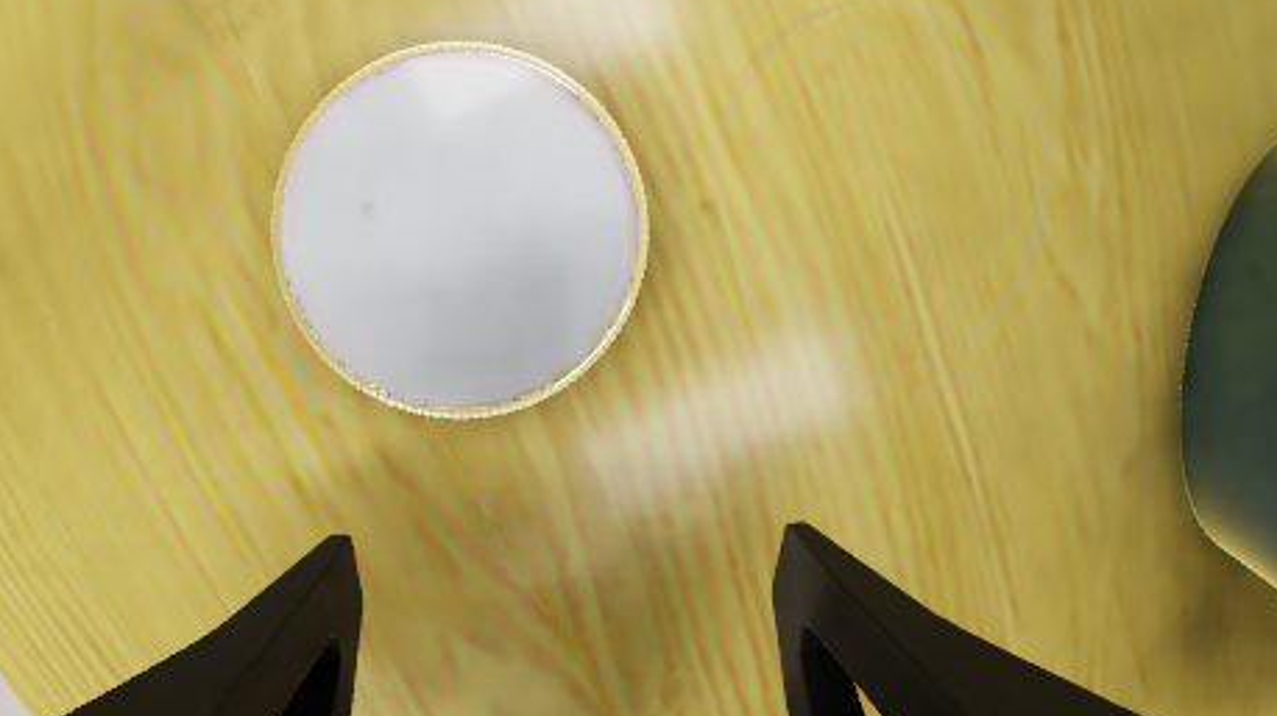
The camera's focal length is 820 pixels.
How wide must the gripper open to fit around the round jar lid at column 447, row 252? Report lengths in cm.
Looks like 8.6 centimeters.
What's the camera depth reading for the round jar lid at column 447, row 252? Report lengths in cm.
It's roughly 18.5 centimeters from the lens.
